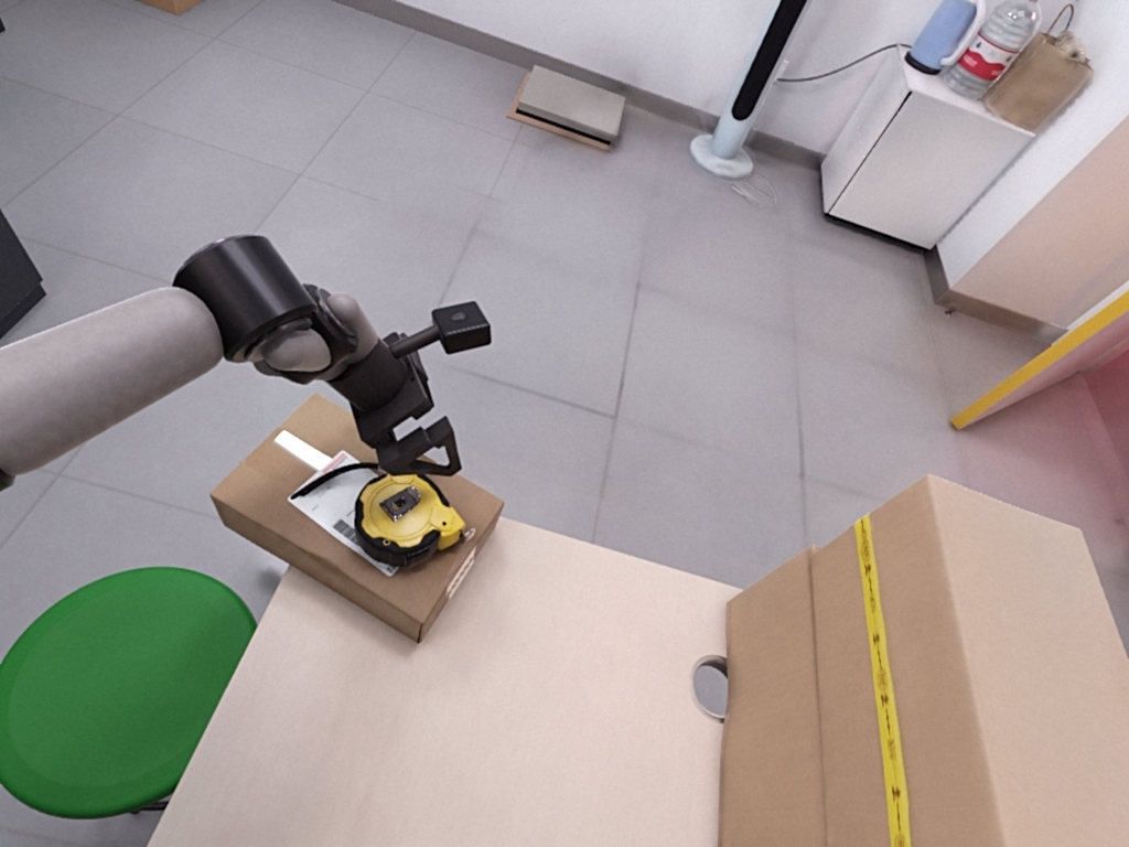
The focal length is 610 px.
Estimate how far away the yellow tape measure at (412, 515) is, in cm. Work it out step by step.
True size ≈ 8.9 cm
Edges: (367, 555), (440, 491)
Size in the image = √((440 − 367)² + (555 − 491)²) = 97 px
Depth = focal length × true size / size in the image = 610 × 8.9 / 97 = 56.0 cm
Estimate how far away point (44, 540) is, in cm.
125.5
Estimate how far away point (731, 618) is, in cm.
70.1
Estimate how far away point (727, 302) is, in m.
2.21
